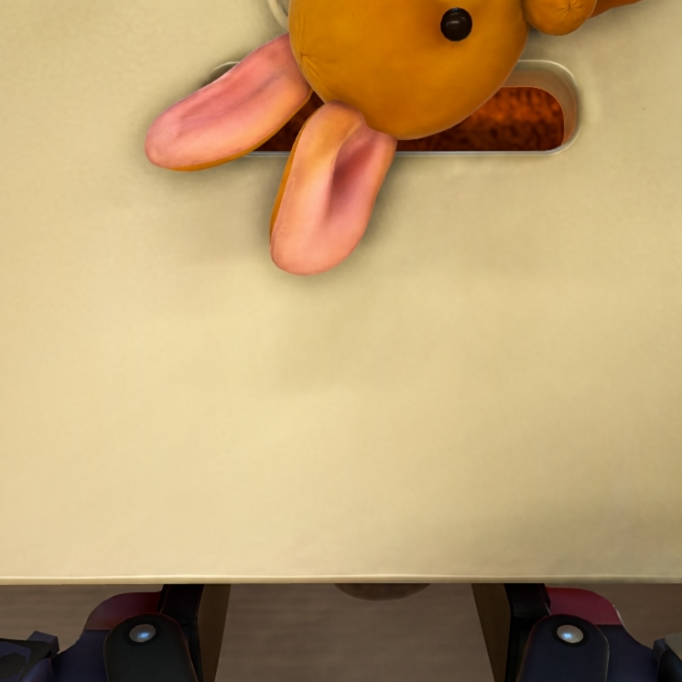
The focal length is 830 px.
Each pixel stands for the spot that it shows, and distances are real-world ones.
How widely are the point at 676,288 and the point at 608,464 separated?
2.9 cm

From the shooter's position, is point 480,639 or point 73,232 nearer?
point 73,232

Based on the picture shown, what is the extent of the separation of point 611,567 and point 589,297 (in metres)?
0.041

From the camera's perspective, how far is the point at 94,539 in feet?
0.413

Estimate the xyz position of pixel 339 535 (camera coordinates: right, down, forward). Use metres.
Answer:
(0.000, 0.030, 0.126)

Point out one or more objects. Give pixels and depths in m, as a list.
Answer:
- orange stuffed animal [364, 80]: 0.107 m

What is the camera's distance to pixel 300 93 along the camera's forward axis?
11.5 cm

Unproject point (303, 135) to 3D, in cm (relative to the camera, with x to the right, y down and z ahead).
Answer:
(-0.5, -2.7, 10.9)

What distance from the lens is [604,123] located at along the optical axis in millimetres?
129

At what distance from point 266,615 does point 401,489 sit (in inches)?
4.83

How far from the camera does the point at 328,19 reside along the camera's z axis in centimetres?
10.4

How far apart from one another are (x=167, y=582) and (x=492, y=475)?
2.06 inches

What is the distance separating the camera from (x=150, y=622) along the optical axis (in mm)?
130

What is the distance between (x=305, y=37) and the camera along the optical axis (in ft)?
0.352

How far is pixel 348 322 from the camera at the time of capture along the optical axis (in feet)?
0.418

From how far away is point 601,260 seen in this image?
0.128 meters

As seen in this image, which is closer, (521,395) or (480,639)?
(521,395)

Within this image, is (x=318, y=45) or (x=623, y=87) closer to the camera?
(x=318, y=45)
